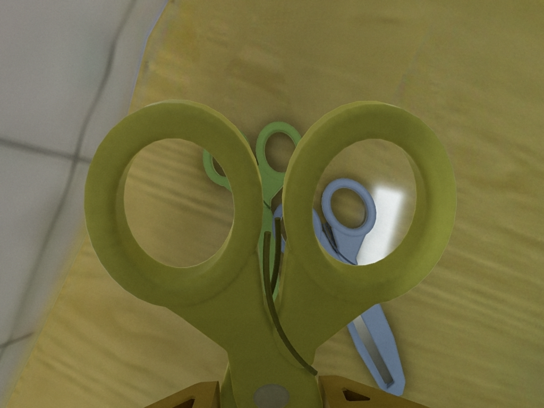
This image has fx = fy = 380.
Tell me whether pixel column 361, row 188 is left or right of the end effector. Right.
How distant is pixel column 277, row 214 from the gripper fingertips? ~0.144 meters.
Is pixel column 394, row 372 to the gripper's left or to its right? Right.
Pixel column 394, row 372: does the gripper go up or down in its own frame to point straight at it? Down.
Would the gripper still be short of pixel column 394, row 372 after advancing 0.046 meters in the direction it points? Yes.
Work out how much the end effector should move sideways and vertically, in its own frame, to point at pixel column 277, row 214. 0.009 meters to the right, 0.012 meters down.
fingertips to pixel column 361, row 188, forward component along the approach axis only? ~0.143 meters.
